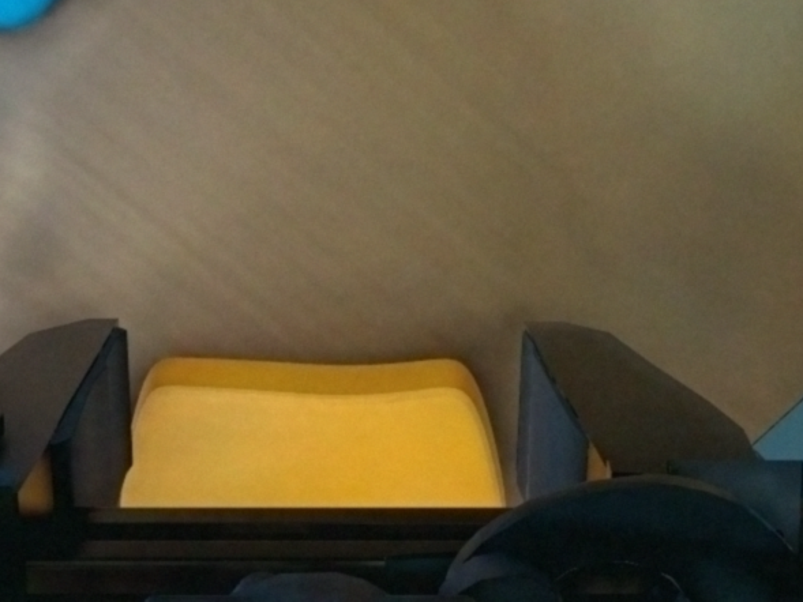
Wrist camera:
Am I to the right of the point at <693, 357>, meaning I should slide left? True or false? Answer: false
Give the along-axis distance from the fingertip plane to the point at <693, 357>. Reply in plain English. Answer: Only counting the approach direction, the point at <693, 357> is forward of the fingertip plane by 1.0 centimeters.
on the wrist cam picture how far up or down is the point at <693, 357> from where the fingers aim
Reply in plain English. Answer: According to the wrist camera, the point at <693, 357> sits relative to the claw's center line at 0.1 centimeters up.
